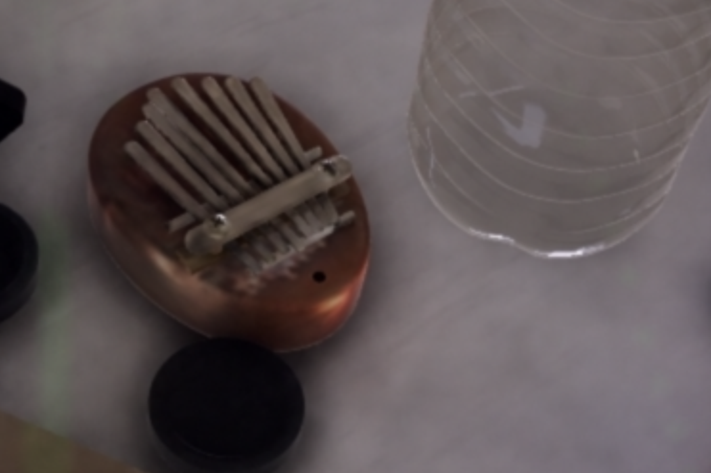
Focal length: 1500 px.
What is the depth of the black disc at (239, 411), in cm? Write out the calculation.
Actual size ≈ 3.1 cm
Edges: (148, 411), (304, 411)
Apparent size = 304 - 148 = 156 px
Depth = focal length × actual size / apparent size = 1500 × 3.1 / 156 = 29.8 cm
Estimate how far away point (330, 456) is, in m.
0.305
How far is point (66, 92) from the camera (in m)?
0.358
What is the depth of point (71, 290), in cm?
32.2
